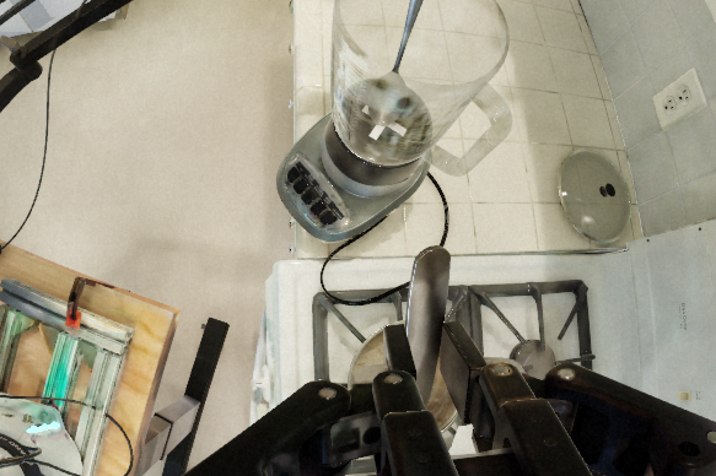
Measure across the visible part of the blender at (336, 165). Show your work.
Actual size ≈ 14.9 cm
Edge pixels: (304, 133), (386, 215)
Size in the image = √((386 − 304)² + (215 − 133)²) = 116 px
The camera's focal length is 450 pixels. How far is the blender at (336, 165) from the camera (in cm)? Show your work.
Distance = focal length × actual size ÷ size in the image = 450 × 14.9 ÷ 116 = 57.8 cm
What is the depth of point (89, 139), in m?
1.550
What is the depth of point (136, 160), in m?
1.557
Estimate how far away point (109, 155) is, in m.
1.547
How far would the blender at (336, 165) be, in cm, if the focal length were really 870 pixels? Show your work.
Distance = focal length × actual size ÷ size in the image = 870 × 14.9 ÷ 116 = 111.8 cm
